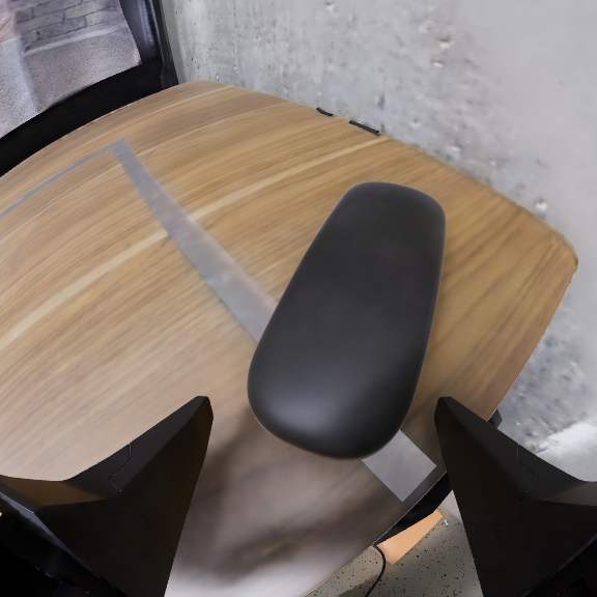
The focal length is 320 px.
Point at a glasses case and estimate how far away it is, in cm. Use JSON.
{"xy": [363, 367], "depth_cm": 10.4}
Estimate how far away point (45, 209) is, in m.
0.240
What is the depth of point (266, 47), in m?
0.349
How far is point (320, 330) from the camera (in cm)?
11.2
